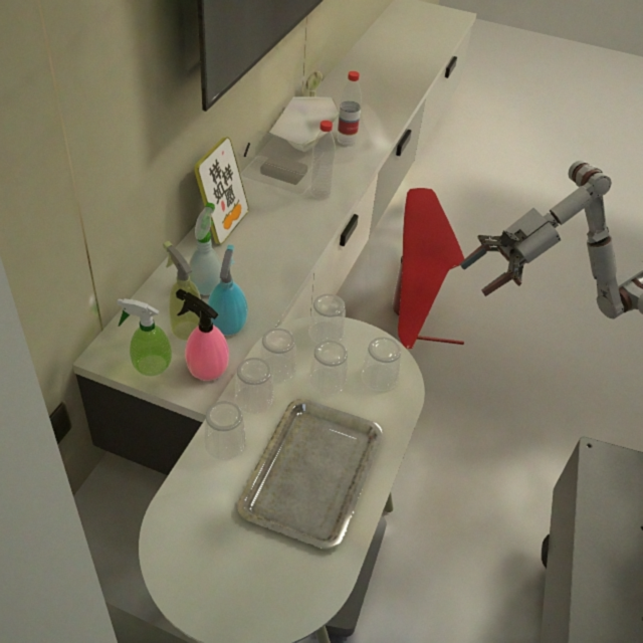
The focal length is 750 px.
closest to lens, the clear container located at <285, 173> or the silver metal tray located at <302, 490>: silver metal tray
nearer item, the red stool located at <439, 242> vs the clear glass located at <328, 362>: clear glass
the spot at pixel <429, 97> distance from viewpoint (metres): 2.7
